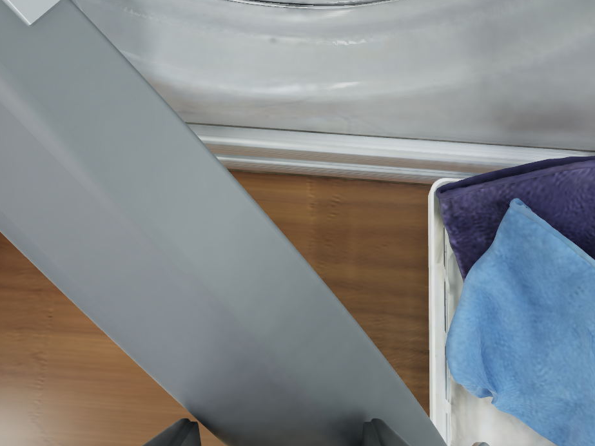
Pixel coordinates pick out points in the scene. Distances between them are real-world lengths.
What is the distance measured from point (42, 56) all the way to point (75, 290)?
0.097 feet

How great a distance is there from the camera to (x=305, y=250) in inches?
16.92

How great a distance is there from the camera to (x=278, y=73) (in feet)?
1.204

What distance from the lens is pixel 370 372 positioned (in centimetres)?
11.6

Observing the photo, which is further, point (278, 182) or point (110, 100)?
point (278, 182)

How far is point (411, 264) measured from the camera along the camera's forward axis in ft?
1.403

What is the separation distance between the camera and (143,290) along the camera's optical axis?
0.101 m

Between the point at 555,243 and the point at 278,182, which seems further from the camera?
the point at 278,182

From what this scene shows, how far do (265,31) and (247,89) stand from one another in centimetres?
2.8

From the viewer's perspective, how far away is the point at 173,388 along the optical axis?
0.109m

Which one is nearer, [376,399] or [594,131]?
[376,399]

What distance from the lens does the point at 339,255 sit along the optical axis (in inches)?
16.89

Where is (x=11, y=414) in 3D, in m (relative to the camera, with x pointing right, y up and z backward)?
(-0.147, -0.098, -0.406)

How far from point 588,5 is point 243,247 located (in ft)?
0.781

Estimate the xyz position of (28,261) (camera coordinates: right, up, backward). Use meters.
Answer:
(-0.146, -0.021, -0.428)

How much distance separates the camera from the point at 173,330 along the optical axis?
10.4 centimetres

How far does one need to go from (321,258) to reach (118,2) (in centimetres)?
16.9
